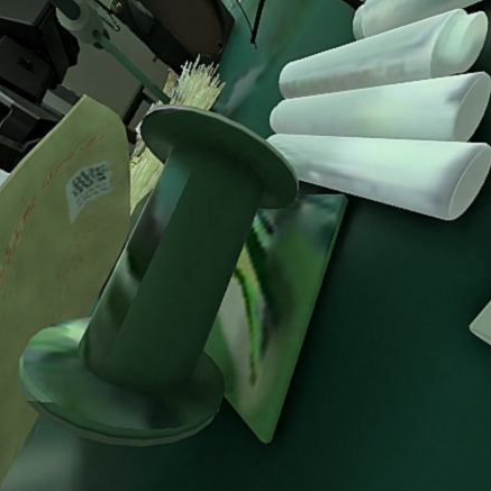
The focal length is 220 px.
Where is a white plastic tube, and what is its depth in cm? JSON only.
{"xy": [444, 170], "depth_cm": 4.9}
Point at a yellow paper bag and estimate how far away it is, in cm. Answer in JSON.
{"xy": [41, 218], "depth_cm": 13.9}
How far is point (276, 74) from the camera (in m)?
0.165
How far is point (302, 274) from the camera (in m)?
0.079
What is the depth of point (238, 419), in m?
0.081
